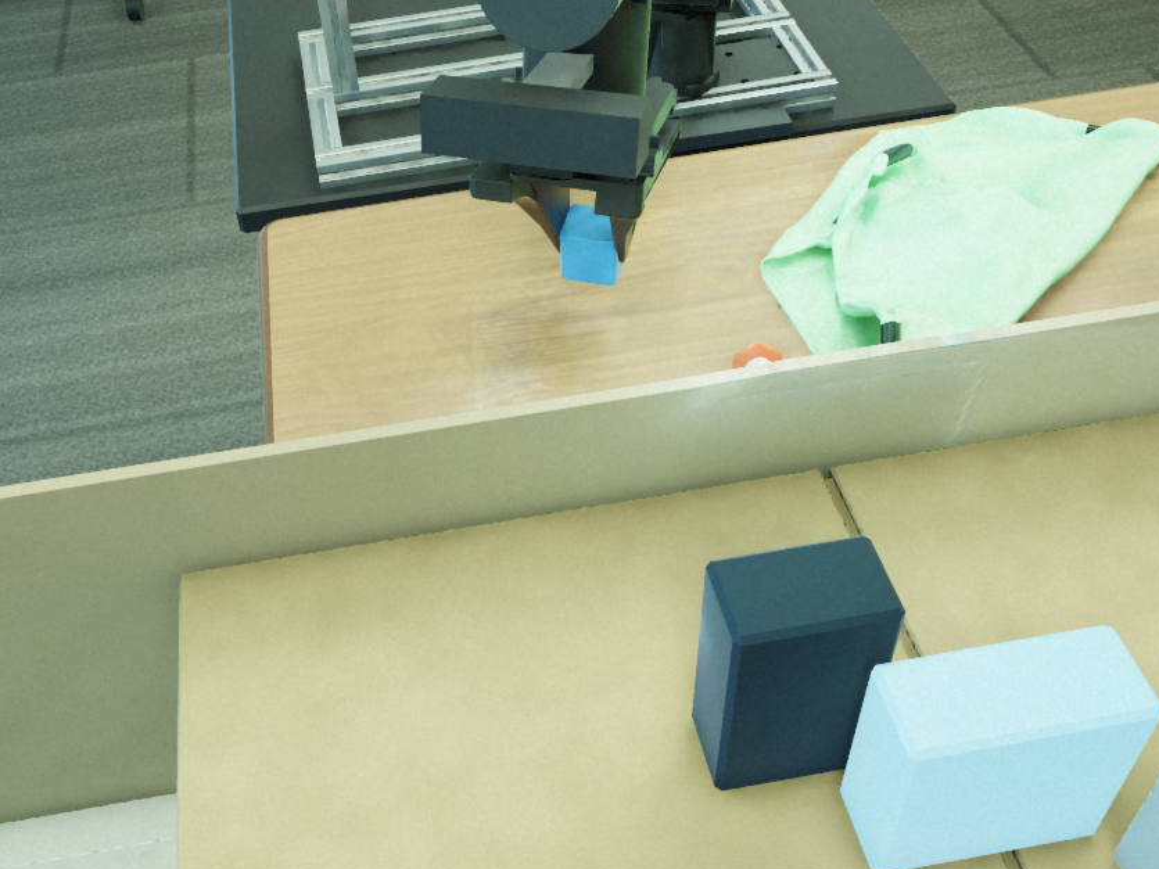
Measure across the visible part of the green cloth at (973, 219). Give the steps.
Physical size ≈ 21.4 cm
Edges: (769, 252), (1131, 195)
Size in the image = √((1131 - 769)² + (252 - 195)²) = 366 px
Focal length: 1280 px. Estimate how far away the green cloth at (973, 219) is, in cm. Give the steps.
Distance from the camera = focal length · physical size / size in the image = 1280 · 21.4 / 366 = 74.8 cm
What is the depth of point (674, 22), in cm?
89.0
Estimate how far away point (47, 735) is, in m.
0.57
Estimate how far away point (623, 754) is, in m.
0.41
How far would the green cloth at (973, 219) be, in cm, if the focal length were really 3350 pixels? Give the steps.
Distance from the camera = focal length · physical size / size in the image = 3350 · 21.4 / 366 = 195.9 cm
